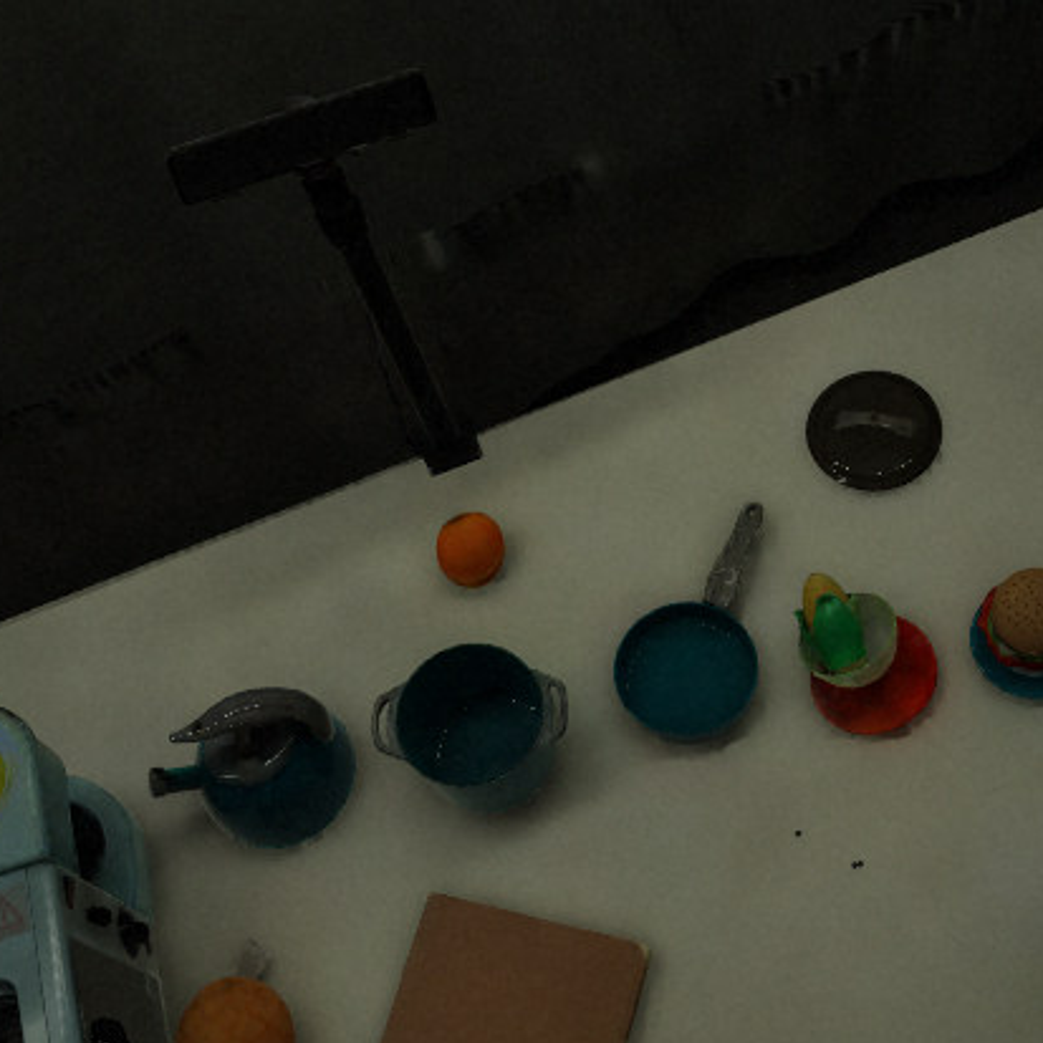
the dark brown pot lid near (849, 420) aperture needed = 0.1 m
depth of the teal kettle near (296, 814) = 1.2 m
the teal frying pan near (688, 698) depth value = 1.3 m
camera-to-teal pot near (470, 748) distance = 1.3 m
